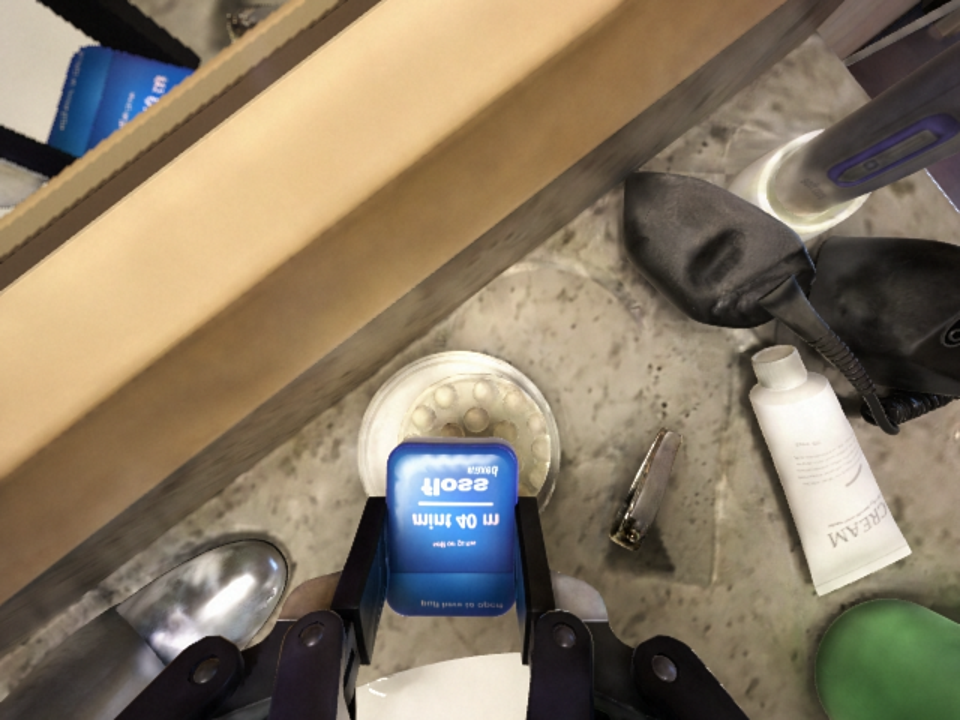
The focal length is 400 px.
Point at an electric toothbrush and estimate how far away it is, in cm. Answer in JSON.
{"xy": [927, 96], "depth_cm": 11.4}
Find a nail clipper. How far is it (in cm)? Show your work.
Location: (647, 486)
Edge pixels: (622, 545), (678, 433)
Apparent size = √((678 − 622)² + (545 − 433)²) = 125 px
Physical size ≈ 5.7 cm
Distance from the camera = focal length × physical size ÷ apparent size = 400 × 5.7 ÷ 125 = 18.2 cm
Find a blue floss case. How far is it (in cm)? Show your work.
Location: (467, 506)
Edge pixels: (452, 438), (452, 616)
Apparent size = 616 − 438 = 178 px
Physical size ≈ 5.2 cm
Distance from the camera = focal length × physical size ÷ apparent size = 400 × 5.2 ÷ 178 = 11.7 cm
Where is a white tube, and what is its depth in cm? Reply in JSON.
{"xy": [851, 518], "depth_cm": 17.2}
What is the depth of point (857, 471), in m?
0.168
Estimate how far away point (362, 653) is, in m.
0.097
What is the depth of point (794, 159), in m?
0.164
